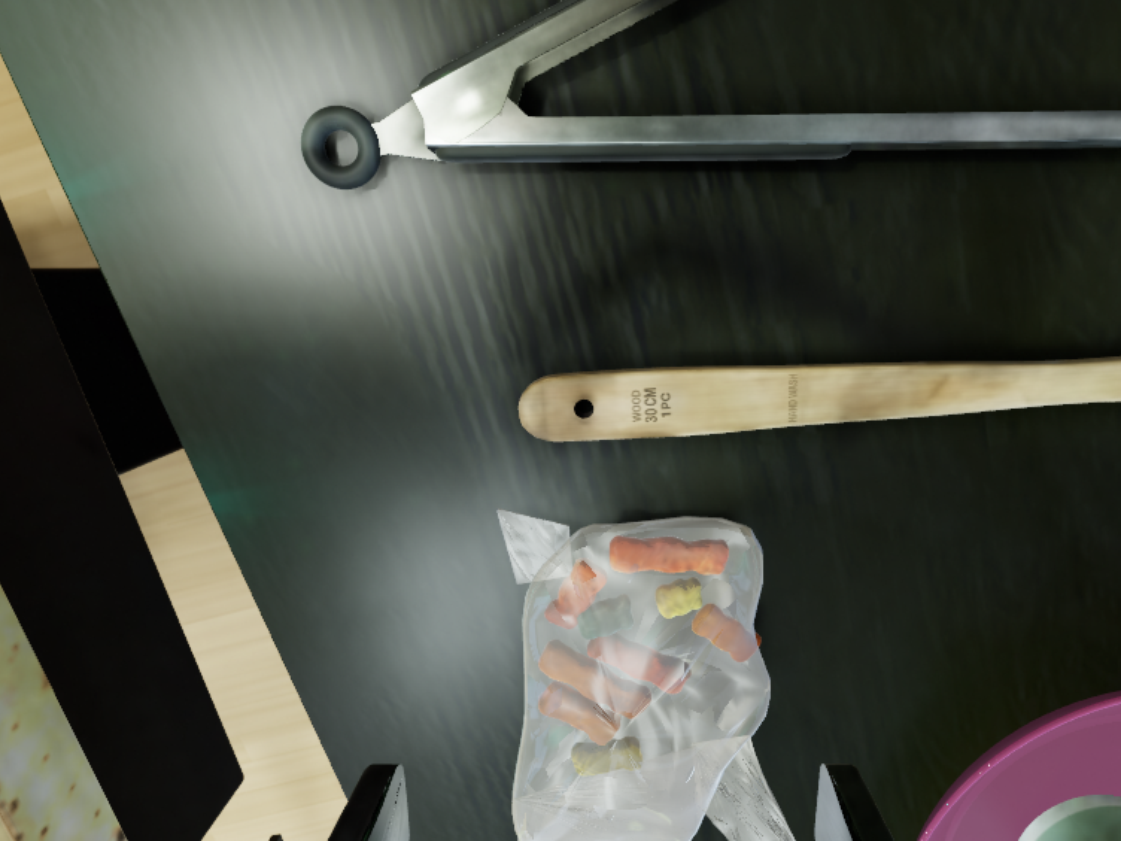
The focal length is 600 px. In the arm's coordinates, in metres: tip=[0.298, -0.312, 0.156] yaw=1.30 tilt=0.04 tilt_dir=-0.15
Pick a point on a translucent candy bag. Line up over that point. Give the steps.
Translucent candy bag: pixel (620, 698)
Spot straight below the gripper: (611, 617)
Error right in the picture ≈ 0.004 m
Error up in the picture ≈ -0.028 m
Picture right, in the arm's axes = (cos(yaw), sin(yaw)) = (cos(1.30), sin(1.30)) = (0.267, 0.964)
Picture up, in the arm's axes = (-sin(yaw), cos(yaw)) = (-0.964, 0.267)
Move = error right × picture right + error up × picture up = 0.004 × (0.267, 0.964) + (-0.028) × (-0.964, 0.267) = (0.028, -0.004) m
Goal = tip + move = (0.298, -0.312) + (0.028, -0.004) = (0.326, -0.316) m
Distance to move = √(0.028² + (-0.004)²) = 0.028 m
Lined up before moving (within 0.02 m)? 0.028 ≥ 0.02, so no
